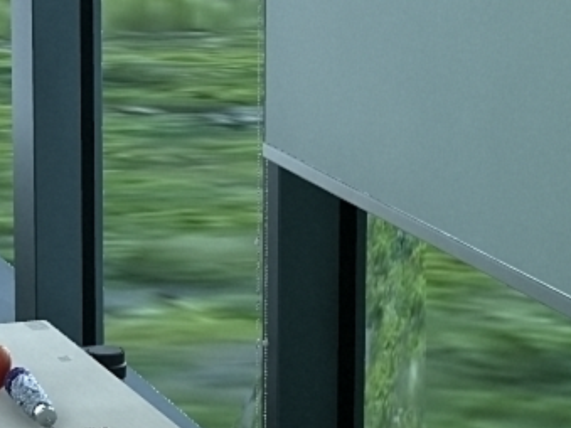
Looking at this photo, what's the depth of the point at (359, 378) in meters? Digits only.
4.93
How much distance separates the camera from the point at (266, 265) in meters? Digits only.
4.90
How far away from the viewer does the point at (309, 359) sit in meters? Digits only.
4.89
